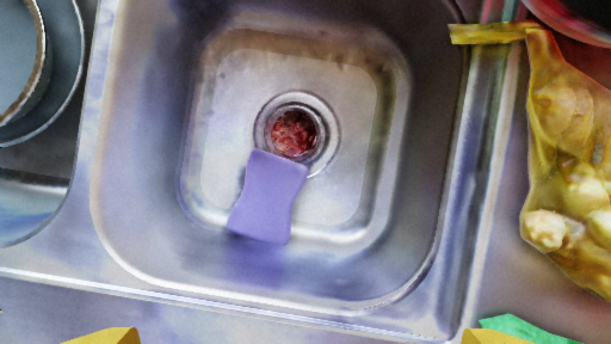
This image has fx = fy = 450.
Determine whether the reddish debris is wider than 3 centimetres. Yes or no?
yes
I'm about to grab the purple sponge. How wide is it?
6.1 centimetres
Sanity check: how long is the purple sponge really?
10.1 centimetres
